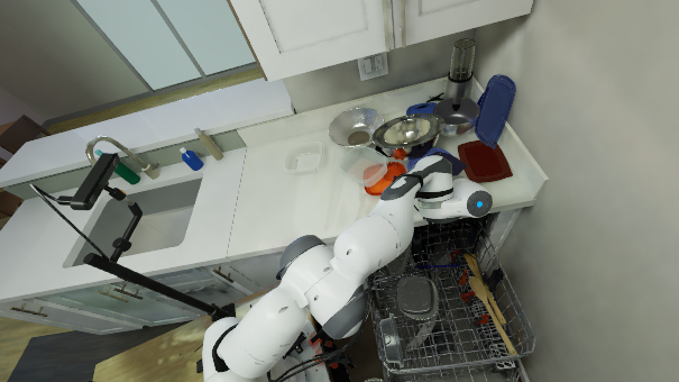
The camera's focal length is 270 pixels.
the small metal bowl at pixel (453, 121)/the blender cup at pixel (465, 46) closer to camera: the blender cup
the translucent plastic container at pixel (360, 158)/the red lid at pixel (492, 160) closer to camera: the red lid
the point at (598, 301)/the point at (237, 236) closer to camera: the point at (598, 301)
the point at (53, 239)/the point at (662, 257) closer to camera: the point at (662, 257)
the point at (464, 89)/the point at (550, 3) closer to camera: the point at (550, 3)
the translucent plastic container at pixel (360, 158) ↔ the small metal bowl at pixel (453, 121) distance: 0.453 m
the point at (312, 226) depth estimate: 1.051 m
